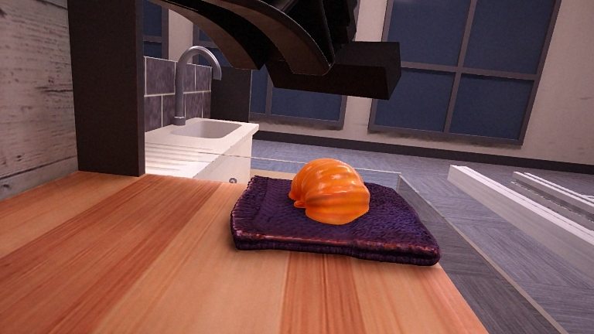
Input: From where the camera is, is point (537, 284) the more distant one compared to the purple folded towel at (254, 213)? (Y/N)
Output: Y.
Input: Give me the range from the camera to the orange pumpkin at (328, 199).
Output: 18.5 cm.
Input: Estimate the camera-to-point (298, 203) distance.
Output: 20.5 cm.
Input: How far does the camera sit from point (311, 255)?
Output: 16.9 cm.
